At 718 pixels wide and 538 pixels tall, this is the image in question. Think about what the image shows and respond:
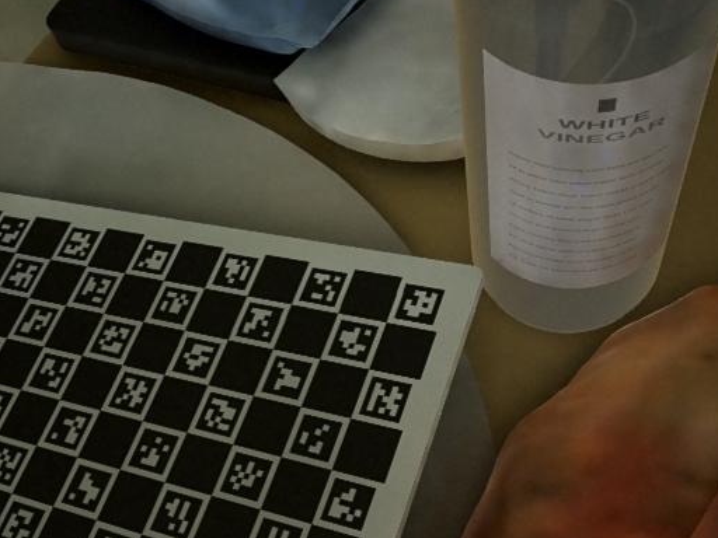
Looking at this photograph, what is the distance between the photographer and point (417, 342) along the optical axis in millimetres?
376

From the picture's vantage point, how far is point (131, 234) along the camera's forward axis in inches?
17.40

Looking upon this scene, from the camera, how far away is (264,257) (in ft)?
1.364

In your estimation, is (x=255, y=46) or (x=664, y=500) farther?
(x=255, y=46)

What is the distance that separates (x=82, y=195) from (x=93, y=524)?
0.173 meters

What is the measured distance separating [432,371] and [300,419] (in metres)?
0.051

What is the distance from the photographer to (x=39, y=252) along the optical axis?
451 millimetres

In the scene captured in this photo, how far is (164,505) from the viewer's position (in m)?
0.367

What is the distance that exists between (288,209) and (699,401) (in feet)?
0.639

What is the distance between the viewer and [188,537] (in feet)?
1.173

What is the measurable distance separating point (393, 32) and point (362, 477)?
212mm

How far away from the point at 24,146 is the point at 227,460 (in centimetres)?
21.9

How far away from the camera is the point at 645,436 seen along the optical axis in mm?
361

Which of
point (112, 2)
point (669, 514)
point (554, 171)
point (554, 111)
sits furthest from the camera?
point (112, 2)

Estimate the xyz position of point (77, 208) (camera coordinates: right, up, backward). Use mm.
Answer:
(-127, 27, -459)

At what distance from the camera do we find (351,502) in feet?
1.144

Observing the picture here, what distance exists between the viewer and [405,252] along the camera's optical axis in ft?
1.468

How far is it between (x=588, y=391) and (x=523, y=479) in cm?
4.5

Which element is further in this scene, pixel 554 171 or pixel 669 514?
pixel 669 514

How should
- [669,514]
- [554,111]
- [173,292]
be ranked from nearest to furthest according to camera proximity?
1. [554,111]
2. [669,514]
3. [173,292]

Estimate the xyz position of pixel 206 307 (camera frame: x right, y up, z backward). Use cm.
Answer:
(-6.1, -1.5, -41.0)

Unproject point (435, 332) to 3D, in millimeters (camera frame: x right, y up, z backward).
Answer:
(28, -23, -376)
